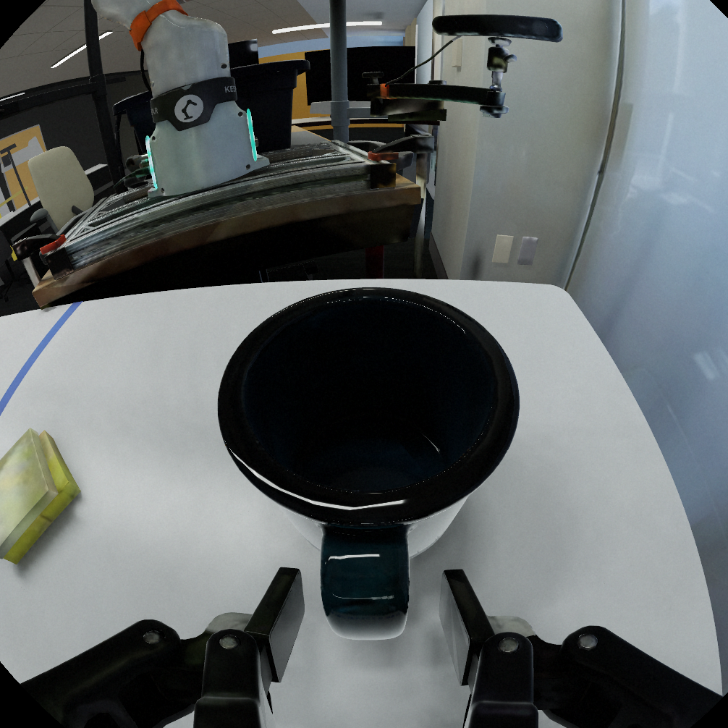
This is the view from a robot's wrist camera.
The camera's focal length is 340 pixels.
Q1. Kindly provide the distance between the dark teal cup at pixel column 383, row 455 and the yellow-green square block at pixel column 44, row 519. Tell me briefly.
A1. Looks like 24.0 cm.

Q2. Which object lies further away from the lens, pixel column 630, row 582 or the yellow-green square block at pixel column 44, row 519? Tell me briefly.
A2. I think the yellow-green square block at pixel column 44, row 519.

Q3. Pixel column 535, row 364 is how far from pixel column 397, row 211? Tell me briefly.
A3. Close to 32.9 cm.

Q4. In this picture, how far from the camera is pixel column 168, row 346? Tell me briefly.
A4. Depth: 26.4 cm.

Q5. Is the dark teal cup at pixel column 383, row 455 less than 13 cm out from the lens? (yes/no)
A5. No

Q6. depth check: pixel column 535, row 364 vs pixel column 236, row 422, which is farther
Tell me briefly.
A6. Pixel column 535, row 364 is further away.

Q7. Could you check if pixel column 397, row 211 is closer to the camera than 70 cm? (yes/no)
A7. Yes

